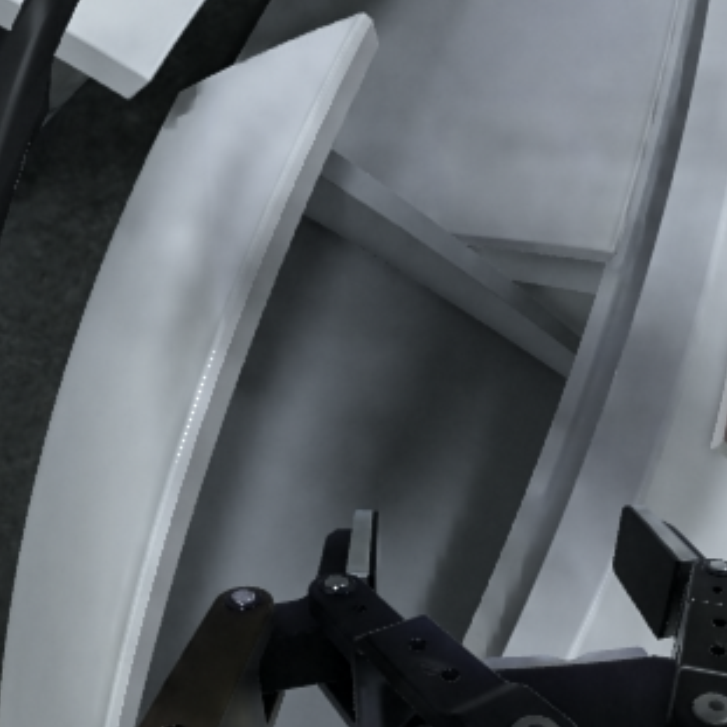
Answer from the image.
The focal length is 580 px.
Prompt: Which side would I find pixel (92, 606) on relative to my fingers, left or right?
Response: Left

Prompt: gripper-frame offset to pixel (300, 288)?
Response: 3.3 inches left, 2.5 inches up, 7.2 inches forward

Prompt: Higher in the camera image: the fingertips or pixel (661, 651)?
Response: The fingertips

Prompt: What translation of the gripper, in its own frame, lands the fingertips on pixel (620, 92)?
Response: 4.6 inches right, 7.7 inches up, 8.2 inches forward

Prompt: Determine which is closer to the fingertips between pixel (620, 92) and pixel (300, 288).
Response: Pixel (300, 288)

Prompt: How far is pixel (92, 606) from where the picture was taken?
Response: About 7.4 inches

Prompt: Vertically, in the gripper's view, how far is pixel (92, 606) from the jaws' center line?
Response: 1.6 inches down

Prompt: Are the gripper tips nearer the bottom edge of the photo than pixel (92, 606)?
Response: No

